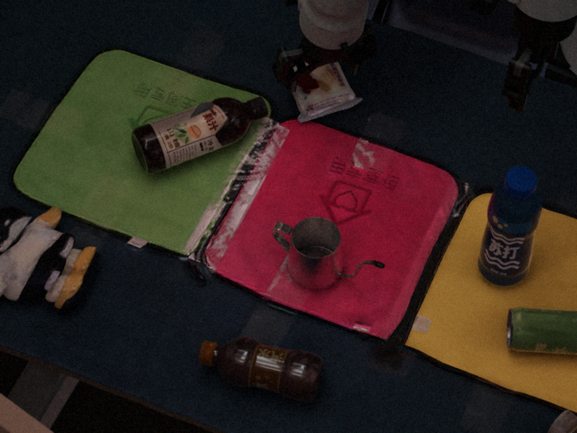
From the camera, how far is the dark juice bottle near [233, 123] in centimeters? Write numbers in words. two hundred twenty-two centimetres
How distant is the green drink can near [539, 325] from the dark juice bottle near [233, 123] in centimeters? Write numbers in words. fifty-one centimetres
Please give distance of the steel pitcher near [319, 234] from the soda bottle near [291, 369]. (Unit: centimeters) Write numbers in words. twenty-two centimetres
